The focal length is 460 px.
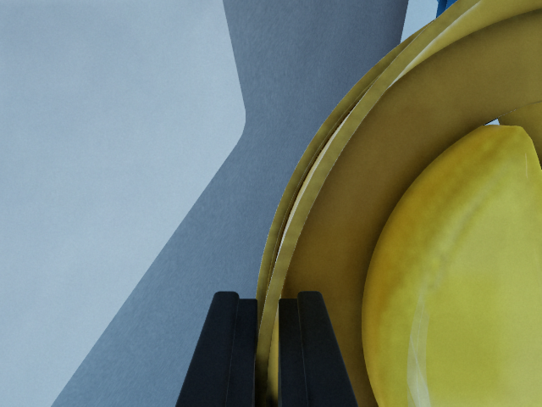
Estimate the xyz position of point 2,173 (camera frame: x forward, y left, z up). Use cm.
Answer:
(38.7, 22.7, 2.5)

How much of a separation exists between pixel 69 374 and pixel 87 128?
13.32 inches

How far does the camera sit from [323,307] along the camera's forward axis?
0.232 ft

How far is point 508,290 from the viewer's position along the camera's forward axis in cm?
8.2

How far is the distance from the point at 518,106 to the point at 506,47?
1.3 centimetres

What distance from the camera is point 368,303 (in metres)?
0.099

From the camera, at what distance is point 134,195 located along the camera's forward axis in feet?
1.861

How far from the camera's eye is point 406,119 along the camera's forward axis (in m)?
0.099

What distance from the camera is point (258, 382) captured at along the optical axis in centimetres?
6.2

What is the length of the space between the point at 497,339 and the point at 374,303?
0.076ft

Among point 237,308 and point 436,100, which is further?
point 436,100

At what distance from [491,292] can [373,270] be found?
2.5cm

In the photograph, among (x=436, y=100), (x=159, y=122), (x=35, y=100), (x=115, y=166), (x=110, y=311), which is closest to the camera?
(x=436, y=100)

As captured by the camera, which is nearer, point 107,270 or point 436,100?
point 436,100

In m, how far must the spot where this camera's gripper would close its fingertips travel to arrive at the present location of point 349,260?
0.032

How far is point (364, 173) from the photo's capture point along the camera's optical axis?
10.1 cm

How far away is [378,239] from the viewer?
0.103 meters

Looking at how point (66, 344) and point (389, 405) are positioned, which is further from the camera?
point (66, 344)

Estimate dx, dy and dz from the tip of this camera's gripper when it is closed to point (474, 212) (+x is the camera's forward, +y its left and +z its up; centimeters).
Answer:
(0.3, -3.7, 2.4)

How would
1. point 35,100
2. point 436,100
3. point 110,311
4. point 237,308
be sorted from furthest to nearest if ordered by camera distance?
point 110,311, point 35,100, point 436,100, point 237,308

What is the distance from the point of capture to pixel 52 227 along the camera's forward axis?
464 mm

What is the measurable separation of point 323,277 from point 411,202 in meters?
0.026

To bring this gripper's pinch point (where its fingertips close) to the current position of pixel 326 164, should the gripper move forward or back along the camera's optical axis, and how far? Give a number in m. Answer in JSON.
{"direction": "back", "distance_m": 0.019}

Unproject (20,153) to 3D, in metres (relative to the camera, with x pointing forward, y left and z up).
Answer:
(0.395, 0.217, 0.043)

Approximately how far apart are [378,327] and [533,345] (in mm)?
27

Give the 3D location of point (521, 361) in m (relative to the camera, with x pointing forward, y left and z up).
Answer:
(0.082, -0.045, -0.028)

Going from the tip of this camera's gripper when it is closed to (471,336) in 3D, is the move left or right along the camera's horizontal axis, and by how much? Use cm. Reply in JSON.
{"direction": "right", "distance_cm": 3.7}
